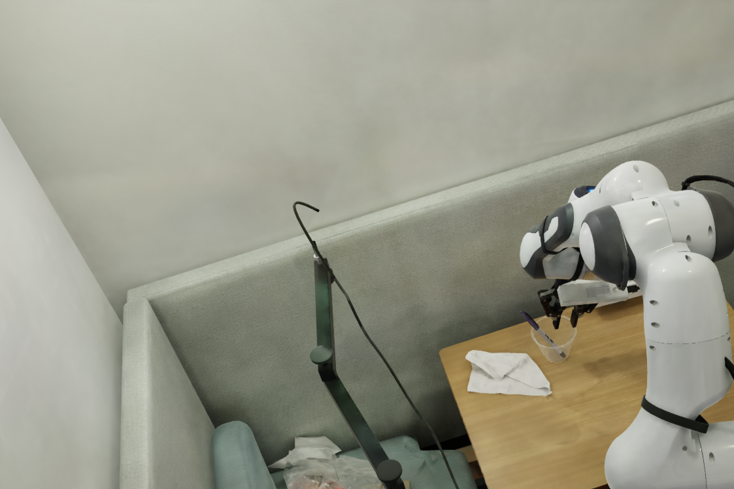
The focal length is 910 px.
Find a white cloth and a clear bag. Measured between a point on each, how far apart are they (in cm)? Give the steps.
White cloth: pixel (508, 380), depth ≈ 200.5 cm
Clear bag: pixel (310, 459), depth ≈ 225.8 cm
Gap in the image plane ≈ 50.9 cm
Depth gap = 225.8 - 200.5 = 25.3 cm
Straight-line distance = √(gap in the image plane² + depth gap²) = √(50.9² + 25.3²) = 56.8 cm
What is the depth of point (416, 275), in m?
2.076
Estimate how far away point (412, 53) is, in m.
1.795
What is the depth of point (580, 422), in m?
1.891
